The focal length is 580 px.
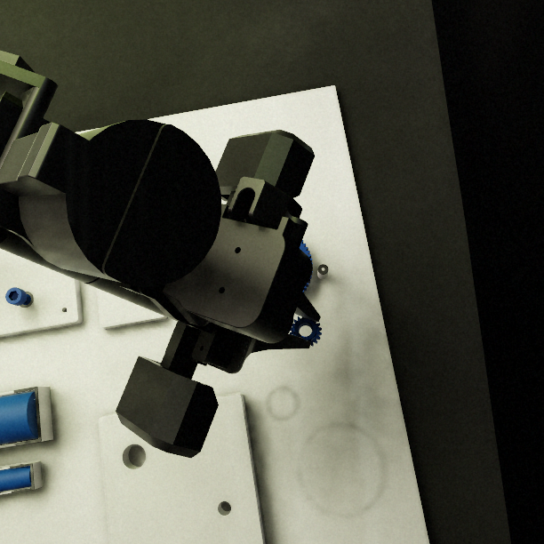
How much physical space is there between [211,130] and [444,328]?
0.242 metres

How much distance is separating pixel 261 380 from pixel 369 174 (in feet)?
0.598

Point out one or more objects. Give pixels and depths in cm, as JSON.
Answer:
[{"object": "thin blue cylinder", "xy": [4, 484], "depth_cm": 41.0}, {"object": "small blue bolt", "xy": [22, 297], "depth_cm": 42.5}]

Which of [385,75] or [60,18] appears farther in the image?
[60,18]

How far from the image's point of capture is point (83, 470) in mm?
423

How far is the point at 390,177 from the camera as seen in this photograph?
46.0 centimetres

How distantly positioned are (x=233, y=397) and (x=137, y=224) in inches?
9.59

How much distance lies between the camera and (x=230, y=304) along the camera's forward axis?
10.22 inches

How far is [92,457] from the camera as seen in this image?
0.424 meters

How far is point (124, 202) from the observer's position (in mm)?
193

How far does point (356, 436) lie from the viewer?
41.5 cm

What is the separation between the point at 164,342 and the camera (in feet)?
1.438

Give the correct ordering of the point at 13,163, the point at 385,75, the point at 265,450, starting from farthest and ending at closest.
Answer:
1. the point at 385,75
2. the point at 265,450
3. the point at 13,163

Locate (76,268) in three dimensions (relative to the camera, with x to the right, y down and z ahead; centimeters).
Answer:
(-7.1, -0.1, 21.1)

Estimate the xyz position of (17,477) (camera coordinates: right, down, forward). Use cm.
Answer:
(-18.0, 14.6, 41.0)

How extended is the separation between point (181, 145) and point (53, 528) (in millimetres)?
337

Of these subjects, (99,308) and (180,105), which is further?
(180,105)

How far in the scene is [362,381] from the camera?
0.423 m
